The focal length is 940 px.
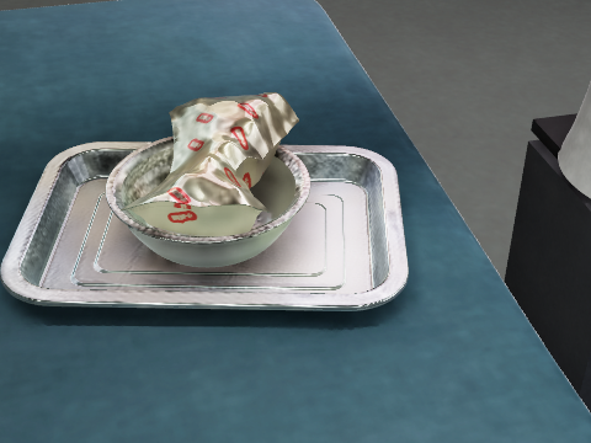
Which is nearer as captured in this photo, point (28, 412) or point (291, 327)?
point (28, 412)

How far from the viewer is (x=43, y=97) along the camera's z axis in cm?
79.3

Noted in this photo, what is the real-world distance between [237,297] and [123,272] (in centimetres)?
8.9

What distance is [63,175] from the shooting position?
0.663 m

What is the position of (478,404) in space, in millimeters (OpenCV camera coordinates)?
(100, 100, 508)

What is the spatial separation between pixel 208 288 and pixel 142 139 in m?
0.196

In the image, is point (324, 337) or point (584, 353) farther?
point (584, 353)

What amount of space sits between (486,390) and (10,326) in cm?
28.0

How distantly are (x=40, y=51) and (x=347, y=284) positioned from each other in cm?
43.2

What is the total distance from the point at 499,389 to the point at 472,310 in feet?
0.220

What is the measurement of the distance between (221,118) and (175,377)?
17.2cm

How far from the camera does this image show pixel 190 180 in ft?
1.785

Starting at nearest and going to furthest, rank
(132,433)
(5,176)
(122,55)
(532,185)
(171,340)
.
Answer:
(132,433) < (171,340) < (5,176) < (532,185) < (122,55)

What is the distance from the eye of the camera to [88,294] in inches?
21.72

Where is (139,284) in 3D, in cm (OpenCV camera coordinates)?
(-9.7, 4.0, 58.8)

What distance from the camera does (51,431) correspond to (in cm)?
49.3

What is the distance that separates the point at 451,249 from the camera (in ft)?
2.044

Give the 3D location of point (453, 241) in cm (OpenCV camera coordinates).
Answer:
(10.7, 1.4, 63.0)

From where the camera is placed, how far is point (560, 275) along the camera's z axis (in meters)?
0.722

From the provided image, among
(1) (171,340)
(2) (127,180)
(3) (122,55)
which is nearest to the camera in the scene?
(1) (171,340)

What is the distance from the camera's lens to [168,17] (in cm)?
93.1

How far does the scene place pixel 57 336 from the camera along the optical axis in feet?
1.813

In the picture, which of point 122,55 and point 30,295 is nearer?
point 30,295
